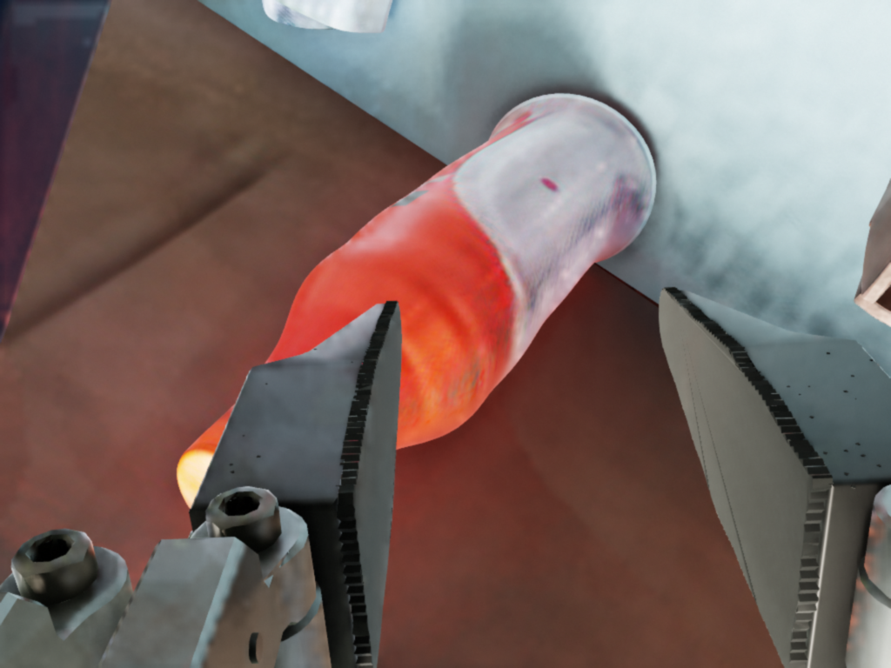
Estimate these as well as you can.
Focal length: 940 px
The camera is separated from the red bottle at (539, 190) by 416 millimeters.
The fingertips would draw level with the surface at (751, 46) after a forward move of 335 millimeters.
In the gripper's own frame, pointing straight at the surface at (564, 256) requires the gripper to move down.
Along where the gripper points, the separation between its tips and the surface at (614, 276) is 381 millimeters.
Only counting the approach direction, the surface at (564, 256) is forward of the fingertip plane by 271 millimeters.
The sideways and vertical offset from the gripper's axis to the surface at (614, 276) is 81 millimeters to the right and 138 millimeters down.
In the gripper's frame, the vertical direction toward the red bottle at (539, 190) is down.
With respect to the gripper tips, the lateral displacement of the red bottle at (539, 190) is 27 millimeters to the right.
